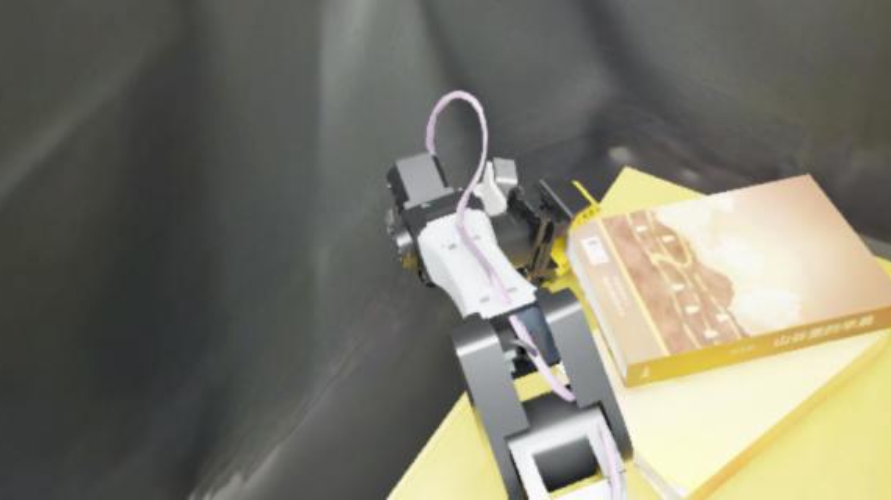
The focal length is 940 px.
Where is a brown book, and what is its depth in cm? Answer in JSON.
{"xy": [805, 277], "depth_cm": 88.6}
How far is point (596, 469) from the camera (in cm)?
63.0
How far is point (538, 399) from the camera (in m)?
0.65
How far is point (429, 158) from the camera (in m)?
0.93
